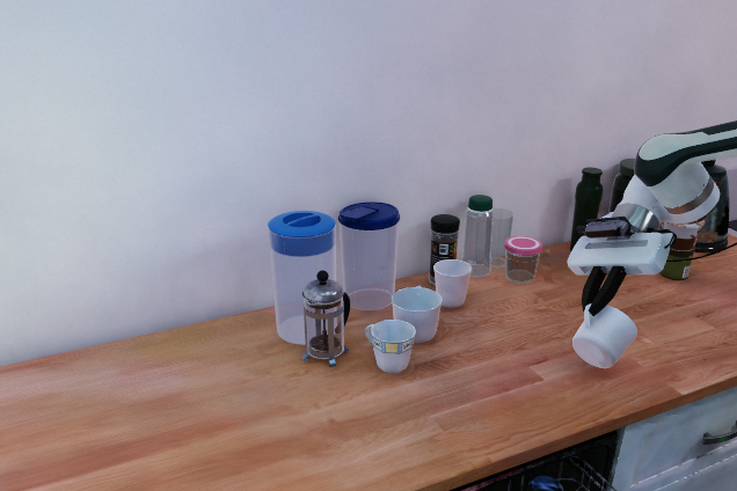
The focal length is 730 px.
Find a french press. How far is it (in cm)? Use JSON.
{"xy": [318, 316], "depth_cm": 134.1}
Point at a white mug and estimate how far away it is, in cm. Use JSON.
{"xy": [411, 312], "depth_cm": 142.1}
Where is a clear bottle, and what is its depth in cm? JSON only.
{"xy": [473, 229], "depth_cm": 168.0}
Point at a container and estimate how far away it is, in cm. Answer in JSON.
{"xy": [363, 228], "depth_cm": 148.3}
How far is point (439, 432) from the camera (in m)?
1.221
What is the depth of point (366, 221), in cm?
148.1
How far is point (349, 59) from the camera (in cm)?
143.6
